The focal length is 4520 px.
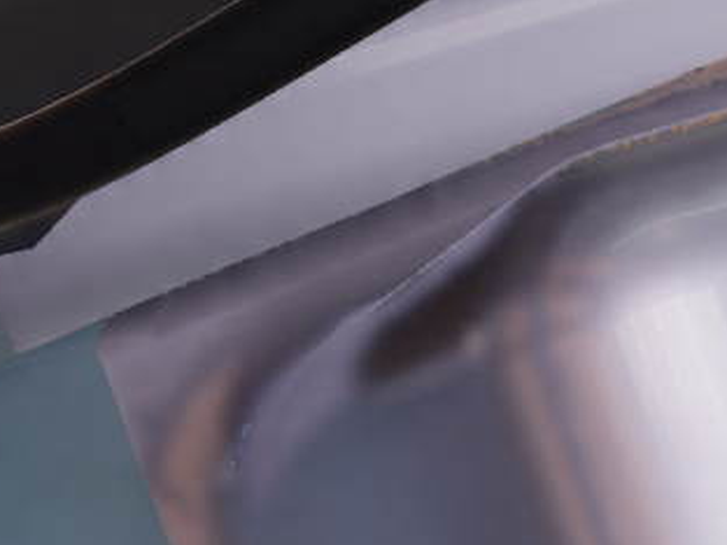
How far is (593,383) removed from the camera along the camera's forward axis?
66.0cm

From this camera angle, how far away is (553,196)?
0.674 m

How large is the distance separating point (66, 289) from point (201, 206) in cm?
3.9

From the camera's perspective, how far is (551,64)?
1.083 metres

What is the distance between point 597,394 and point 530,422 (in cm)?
1.3

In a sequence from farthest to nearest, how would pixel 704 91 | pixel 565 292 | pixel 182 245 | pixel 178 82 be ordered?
pixel 182 245 → pixel 704 91 → pixel 565 292 → pixel 178 82

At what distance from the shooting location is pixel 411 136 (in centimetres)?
106.9

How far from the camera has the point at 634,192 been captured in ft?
2.189

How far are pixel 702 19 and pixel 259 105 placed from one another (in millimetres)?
116

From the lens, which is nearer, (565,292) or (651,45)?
(565,292)

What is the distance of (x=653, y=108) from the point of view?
78.4 cm

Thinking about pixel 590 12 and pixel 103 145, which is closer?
pixel 103 145

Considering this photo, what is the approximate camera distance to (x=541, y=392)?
0.665m

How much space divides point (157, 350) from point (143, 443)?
0.017 meters

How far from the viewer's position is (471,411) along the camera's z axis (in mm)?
684

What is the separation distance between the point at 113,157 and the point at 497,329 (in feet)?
0.446

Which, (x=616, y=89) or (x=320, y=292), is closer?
(x=320, y=292)

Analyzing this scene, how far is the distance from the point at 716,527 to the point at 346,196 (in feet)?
1.355

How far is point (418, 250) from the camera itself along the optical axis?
79.9 centimetres

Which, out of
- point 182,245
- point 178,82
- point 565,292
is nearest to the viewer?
point 178,82

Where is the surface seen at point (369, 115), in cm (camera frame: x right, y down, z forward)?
(0.1, -3.7, 106.7)

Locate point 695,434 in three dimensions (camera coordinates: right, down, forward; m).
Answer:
(0.048, 0.024, 0.656)

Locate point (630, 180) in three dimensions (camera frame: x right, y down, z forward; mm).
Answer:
(40, -14, 670)
